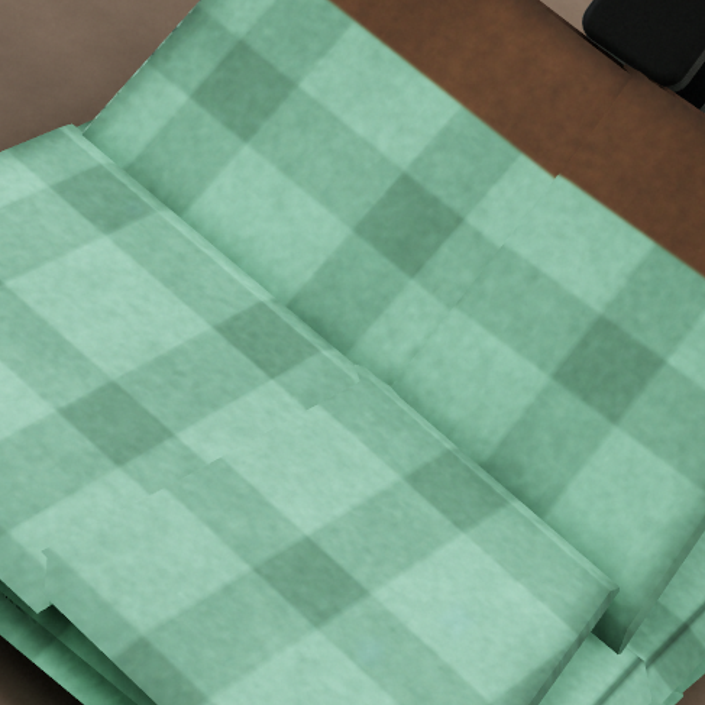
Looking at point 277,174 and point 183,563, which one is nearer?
point 183,563

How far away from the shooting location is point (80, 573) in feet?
1.257

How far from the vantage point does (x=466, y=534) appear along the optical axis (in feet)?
1.390

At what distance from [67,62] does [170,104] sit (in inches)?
2.12

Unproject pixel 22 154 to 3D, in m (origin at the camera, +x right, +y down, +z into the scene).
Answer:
(-0.058, -0.035, 0.453)

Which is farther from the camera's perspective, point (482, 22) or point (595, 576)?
point (482, 22)

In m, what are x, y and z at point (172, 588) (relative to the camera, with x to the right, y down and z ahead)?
(-0.027, 0.036, 0.388)

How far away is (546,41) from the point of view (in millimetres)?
457

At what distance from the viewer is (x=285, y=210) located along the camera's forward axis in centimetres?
45.7

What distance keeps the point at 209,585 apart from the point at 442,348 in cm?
7.5

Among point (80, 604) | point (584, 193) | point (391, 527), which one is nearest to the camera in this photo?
point (80, 604)

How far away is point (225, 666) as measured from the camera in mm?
380

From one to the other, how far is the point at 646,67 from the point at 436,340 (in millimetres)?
61

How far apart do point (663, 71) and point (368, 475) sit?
90mm

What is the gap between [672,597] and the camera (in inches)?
17.57

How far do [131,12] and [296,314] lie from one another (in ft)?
0.360

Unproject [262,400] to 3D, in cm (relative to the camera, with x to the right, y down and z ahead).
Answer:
(-1.5, 0.8, 42.9)

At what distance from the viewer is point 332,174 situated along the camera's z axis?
457 mm

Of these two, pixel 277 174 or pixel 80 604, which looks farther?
pixel 277 174

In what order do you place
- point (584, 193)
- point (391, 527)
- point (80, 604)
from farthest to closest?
point (584, 193), point (391, 527), point (80, 604)

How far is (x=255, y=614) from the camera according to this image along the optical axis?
0.391 m

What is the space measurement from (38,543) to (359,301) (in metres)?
0.090

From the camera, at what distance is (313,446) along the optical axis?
0.425 metres
